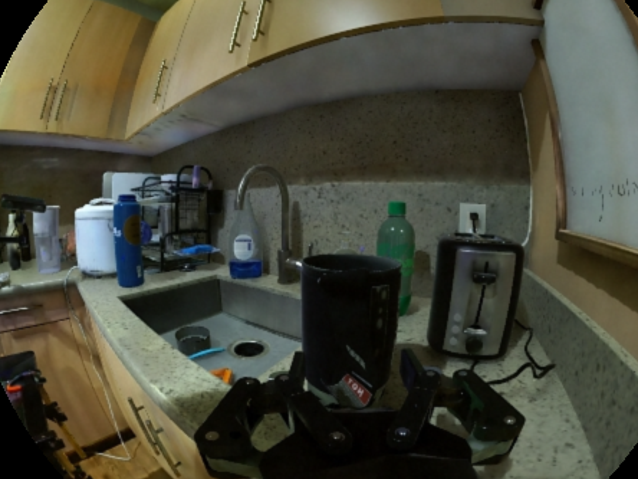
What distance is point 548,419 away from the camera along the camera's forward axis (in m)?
0.154

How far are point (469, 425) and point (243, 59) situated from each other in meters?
0.742

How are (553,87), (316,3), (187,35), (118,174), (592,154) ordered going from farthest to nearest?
(118,174), (187,35), (316,3), (553,87), (592,154)

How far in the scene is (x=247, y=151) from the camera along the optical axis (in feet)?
3.032

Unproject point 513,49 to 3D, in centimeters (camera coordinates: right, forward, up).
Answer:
(39.5, 30.4, 39.1)

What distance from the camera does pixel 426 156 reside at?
0.615 meters

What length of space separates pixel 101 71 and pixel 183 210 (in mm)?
913

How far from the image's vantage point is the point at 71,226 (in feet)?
3.101

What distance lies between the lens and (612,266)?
0.152m

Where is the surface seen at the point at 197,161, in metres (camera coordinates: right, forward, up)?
(-0.594, 1.098, 0.368)

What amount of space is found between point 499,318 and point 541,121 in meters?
0.449

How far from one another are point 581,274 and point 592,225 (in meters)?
0.086

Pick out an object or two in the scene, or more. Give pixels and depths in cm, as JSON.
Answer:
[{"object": "black toaster", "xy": [495, 285], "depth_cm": 29.2}, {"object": "drawer", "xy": [62, 312], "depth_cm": 58.0}, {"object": "dish soap bottle", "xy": [246, 240], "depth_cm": 82.8}, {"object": "blue water bottle", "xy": [127, 216], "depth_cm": 59.9}, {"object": "framed whiteboard", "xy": [611, 150], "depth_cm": 13.5}]

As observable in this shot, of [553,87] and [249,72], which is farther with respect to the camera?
[249,72]

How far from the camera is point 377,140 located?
678 millimetres

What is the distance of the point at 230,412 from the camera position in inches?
3.68

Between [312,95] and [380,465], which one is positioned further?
[312,95]

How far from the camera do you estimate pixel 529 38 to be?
25.0cm
